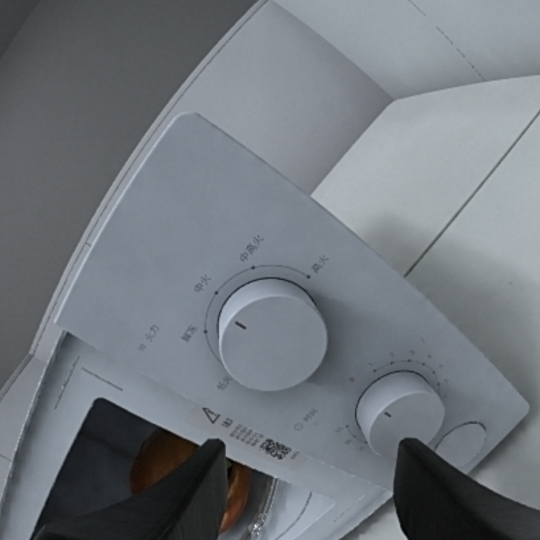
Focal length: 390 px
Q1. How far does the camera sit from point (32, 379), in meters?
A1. That's 0.969 meters.

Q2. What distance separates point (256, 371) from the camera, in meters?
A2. Around 0.131 meters.

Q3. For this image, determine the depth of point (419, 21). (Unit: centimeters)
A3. 57.2 centimeters or so.

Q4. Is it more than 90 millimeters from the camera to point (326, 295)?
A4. Yes

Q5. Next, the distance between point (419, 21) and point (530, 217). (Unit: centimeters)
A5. Straight line: 48.3 centimeters.

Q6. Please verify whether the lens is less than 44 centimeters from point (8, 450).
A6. No

